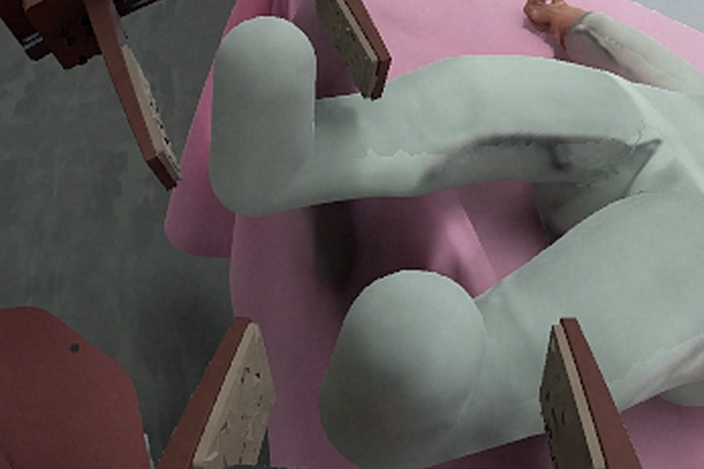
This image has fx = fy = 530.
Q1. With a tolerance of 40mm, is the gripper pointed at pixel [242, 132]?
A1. no

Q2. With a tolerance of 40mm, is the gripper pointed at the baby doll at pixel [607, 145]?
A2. no

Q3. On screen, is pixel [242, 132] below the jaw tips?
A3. no

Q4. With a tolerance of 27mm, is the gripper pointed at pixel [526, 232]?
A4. no

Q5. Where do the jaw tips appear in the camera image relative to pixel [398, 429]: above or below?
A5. above

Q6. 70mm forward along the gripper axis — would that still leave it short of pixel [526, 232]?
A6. yes

